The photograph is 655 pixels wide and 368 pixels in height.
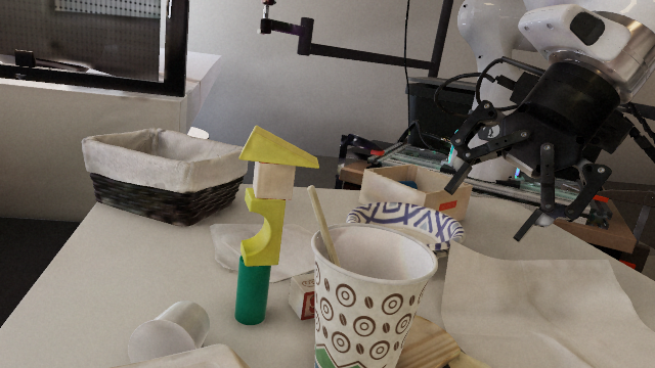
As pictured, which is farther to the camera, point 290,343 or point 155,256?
point 155,256

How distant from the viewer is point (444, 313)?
1.420 feet

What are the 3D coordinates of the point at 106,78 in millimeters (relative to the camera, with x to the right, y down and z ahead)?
(-546, -262, 1033)

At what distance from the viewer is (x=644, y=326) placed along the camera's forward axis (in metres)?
0.462

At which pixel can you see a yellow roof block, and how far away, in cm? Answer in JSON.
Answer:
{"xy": [258, 143], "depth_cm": 32.3}

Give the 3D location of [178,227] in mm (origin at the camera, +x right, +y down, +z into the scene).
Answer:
(-193, 56, 541)

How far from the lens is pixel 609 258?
2.117 feet

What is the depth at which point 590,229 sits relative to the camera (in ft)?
2.663

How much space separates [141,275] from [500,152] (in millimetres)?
400

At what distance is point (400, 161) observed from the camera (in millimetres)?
1017

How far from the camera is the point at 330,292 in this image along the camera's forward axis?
10.78 inches

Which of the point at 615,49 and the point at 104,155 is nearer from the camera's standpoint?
the point at 615,49

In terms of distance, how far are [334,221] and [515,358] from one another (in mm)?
317

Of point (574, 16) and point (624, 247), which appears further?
point (624, 247)

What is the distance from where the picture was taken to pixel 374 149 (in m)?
1.030

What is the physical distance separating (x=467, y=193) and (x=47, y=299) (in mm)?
589

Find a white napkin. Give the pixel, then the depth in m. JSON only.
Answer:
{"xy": [217, 229], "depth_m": 0.546}

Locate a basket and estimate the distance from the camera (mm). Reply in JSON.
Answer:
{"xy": [206, 185], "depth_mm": 536}

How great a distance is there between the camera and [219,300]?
0.404 metres

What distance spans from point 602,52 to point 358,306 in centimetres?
31.9
